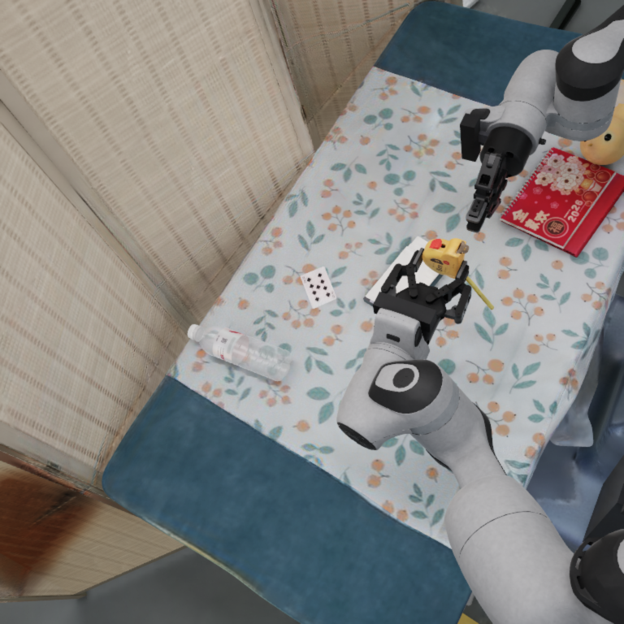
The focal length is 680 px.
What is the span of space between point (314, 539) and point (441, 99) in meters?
1.022

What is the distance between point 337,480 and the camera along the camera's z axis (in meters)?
1.246

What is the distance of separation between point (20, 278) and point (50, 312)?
0.101 m

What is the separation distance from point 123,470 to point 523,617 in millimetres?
910

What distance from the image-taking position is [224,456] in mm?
1313

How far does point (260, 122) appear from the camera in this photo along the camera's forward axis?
4.741ft

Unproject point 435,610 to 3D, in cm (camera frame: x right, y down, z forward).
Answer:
(20.3, 49.0, 111.9)

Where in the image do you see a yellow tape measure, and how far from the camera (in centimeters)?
[448,261], 108.7 centimeters

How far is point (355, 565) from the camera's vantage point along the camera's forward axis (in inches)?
46.28

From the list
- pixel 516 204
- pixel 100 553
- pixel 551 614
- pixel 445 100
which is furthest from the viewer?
pixel 100 553

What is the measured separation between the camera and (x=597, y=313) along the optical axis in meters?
1.285

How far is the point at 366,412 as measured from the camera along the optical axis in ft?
3.133

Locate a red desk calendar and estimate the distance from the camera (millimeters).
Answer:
(571, 196), 1389 millimeters

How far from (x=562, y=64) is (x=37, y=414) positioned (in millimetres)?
1039

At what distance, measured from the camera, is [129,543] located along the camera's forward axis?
173.3 centimetres

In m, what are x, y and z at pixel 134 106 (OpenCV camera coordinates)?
(-0.324, -0.374, 1.246)

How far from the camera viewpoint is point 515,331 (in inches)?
51.31

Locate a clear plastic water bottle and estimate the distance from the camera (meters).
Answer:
[249, 353], 1.329 meters

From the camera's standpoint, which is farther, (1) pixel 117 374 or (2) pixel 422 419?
(1) pixel 117 374

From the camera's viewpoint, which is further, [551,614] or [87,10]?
[87,10]
